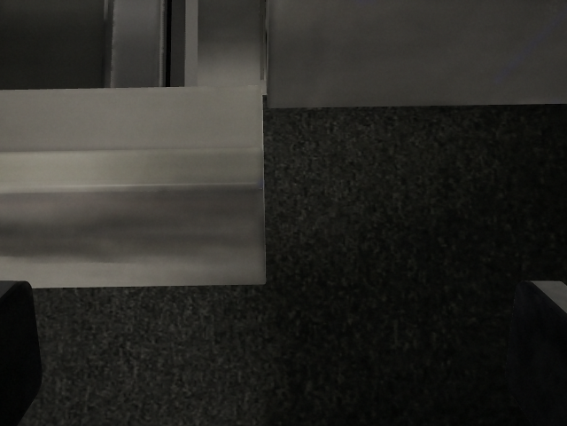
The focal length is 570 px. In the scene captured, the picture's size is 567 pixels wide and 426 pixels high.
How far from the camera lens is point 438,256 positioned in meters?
0.919

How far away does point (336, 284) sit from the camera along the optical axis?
0.905 m

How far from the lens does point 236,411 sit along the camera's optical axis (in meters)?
0.863

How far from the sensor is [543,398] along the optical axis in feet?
0.304

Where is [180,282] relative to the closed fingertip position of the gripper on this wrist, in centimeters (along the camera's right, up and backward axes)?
(-3.7, -0.9, -9.7)

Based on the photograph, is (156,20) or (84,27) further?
(84,27)

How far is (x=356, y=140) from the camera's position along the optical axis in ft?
3.123

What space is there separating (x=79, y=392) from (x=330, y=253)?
0.441 m

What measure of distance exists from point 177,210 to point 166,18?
9.5 centimetres

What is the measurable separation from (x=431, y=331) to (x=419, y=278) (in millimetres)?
83

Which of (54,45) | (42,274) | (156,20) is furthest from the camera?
(54,45)

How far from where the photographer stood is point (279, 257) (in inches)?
35.84

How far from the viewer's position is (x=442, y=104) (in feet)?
0.811

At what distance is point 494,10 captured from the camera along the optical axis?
176 mm

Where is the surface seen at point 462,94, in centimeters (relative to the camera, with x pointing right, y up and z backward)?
(7.3, 4.8, -23.8)

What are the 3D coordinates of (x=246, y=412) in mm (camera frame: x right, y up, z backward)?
(-55, -299, -864)

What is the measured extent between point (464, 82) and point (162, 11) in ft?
0.410

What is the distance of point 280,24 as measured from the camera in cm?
17.9

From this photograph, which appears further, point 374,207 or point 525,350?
point 374,207

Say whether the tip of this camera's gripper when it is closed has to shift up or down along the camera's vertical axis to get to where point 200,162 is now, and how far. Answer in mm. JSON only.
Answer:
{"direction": "up", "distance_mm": 24}

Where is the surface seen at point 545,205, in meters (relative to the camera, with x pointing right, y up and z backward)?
(0.421, 0.012, -0.940)

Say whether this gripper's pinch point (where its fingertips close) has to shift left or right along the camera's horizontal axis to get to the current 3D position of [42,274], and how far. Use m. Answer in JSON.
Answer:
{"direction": "left", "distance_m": 0.073}

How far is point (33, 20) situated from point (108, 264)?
12.3 cm

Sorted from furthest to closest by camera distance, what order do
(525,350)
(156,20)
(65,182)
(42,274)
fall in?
(42,274) > (156,20) > (525,350) > (65,182)

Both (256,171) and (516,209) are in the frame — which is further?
(516,209)

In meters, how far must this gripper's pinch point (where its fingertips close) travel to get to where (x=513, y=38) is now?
0.132

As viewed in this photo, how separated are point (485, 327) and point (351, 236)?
0.247m
